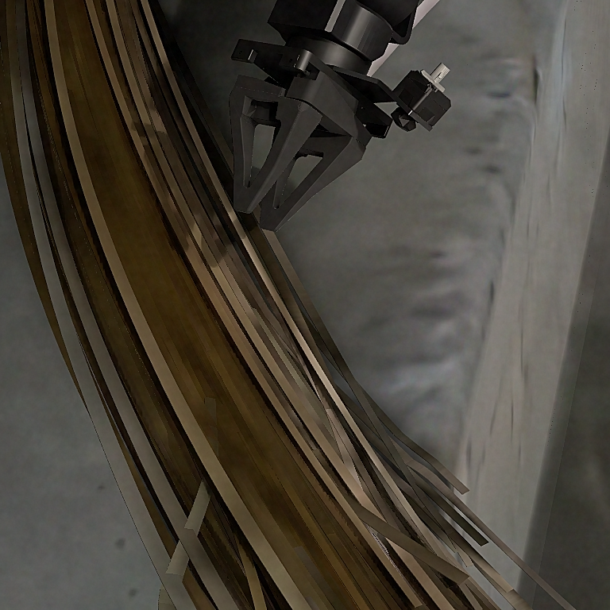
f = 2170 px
<question>Checking: how far is the spot at pixel column 201, row 144 from my camera right now?</question>
<answer>Close to 5.2 feet.</answer>
<question>Checking: how far is the bamboo strip at column 240, row 519 from my camera right now?</question>
<answer>Close to 4.2 feet.</answer>
<question>Checking: how far is the spot at pixel column 349, row 461 from my camera right now?</question>
<answer>Close to 4.6 feet.</answer>
<question>Checking: how far is the spot at pixel column 8, row 188 from my camera right now?</question>
<answer>Close to 5.2 feet.</answer>
<question>Checking: how far is the spot at pixel column 178, row 117 from my camera right now?</question>
<answer>Close to 5.3 feet.</answer>
<question>Checking: how far is the spot at pixel column 129, row 58 from my camera right now?</question>
<answer>Close to 5.5 feet.</answer>
<question>Work out how far the spot at pixel column 12, row 67 is from the camera's viewpoint.</question>
<answer>Looks like 5.2 feet.</answer>
